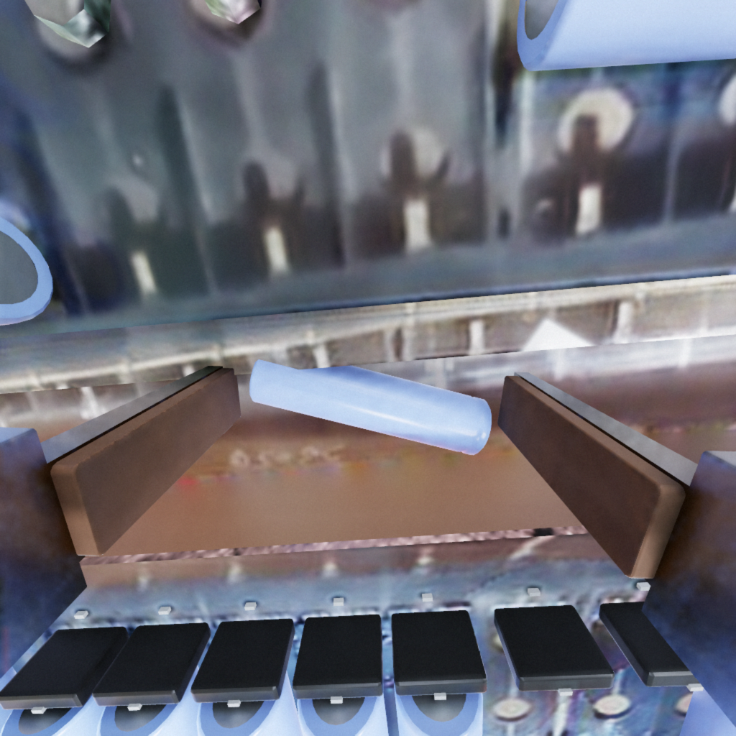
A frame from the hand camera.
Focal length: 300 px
Which sits closer to the camera, point (660,313) or point (242,152), in this frame?
point (242,152)
Where along the depth axis is point (507,417), counting from the camera, in cm?
approximately 7.8 cm
How far is it from point (203,258) over to point (242,152), in cm?
approximately 1.9 cm
How much farther than point (203,258) is point (598,344) from the camera, in cm?
approximately 2.3 cm
Is point (283,693) in excess of 13 cm from the lens?
no
Give the depth of point (406,0) relative to the camera. (Unit: cm)
approximately 4.3 cm
Length of the straight line joining point (283,693) and point (507,417), in cm?
approximately 7.8 cm
